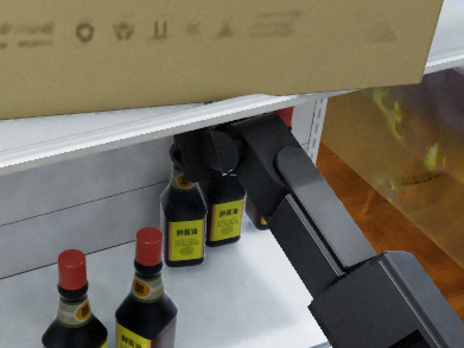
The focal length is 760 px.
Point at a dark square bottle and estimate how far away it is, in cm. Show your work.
Location: (62, 347)
Edge pixels: (43, 345), (106, 345)
Apparent span = 106 − 43 = 63 px
Actual span ≈ 7.3 cm
Distance = focal length × actual span ÷ apparent span = 760 × 7.3 ÷ 63 = 88.1 cm
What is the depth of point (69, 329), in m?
0.832
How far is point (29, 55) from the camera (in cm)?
61.8
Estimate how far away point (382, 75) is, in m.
0.695
